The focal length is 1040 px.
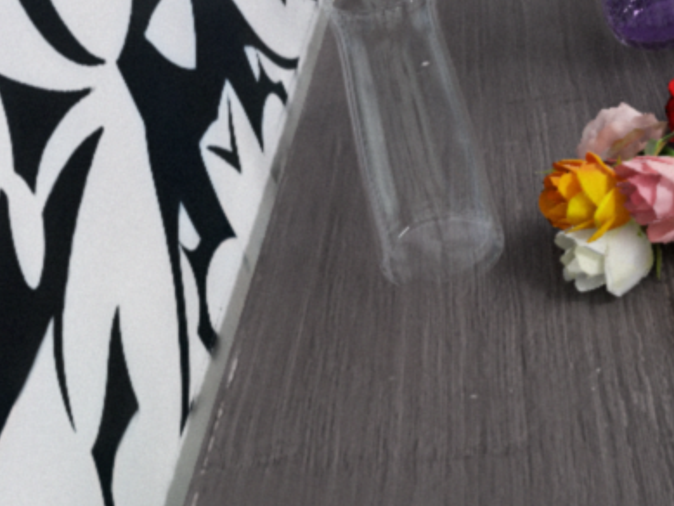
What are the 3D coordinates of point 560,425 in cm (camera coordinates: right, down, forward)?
(12.3, 9.4, 56.6)

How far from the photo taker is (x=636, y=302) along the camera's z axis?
2.056 feet

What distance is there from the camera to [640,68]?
0.847 metres

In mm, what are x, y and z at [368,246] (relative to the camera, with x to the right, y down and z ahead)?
(23, -5, 747)

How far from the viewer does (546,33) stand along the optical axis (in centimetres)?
93.9

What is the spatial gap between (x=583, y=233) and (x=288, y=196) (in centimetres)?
27.3

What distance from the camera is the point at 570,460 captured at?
0.545 m

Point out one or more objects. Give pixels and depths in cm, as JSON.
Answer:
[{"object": "clear vase", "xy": [440, 201], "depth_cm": 64.5}, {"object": "orange flower", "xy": [595, 205], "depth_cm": 63.8}]

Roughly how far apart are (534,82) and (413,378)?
354 mm

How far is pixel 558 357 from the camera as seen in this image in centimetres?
60.7

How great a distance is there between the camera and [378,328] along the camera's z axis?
67.2 cm

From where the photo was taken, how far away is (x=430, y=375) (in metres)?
0.624

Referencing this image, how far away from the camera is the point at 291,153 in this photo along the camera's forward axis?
0.886 m
